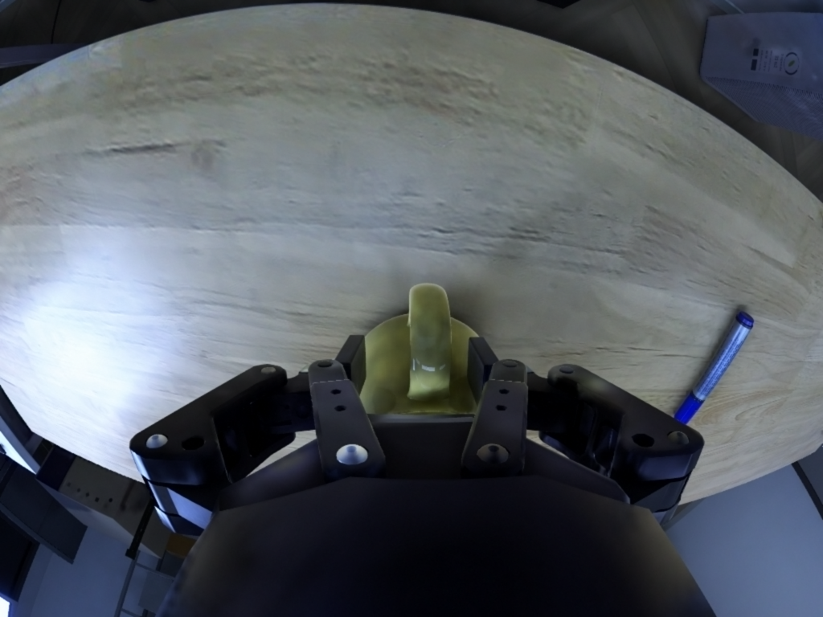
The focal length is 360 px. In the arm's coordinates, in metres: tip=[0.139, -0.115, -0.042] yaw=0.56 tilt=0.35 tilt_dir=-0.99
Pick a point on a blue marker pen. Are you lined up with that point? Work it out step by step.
Blue marker pen: pixel (712, 371)
Spot straight below the gripper: (415, 322)
Gap right in the image: about 0.262 m
Gap up in the image: about -0.064 m
Image right, in the arm's axes = (cos(yaw), sin(yaw)) = (cos(0.56), sin(0.56)) = (0.847, 0.531)
Image up, in the arm's axes = (-sin(yaw), cos(yaw)) = (-0.531, 0.847)
Move = gap right * image right + gap up * image up = 0.262 * (0.847, 0.531) + (-0.064) * (-0.531, 0.847) = (0.256, 0.085) m
New position = tip + move = (0.139, -0.115) + (0.256, 0.085) = (0.395, -0.030) m
Length of the move = sqrt(0.256^2 + 0.085^2) = 0.270 m
Lined up (within 0.02 m)? 0.270 >= 0.02, so no
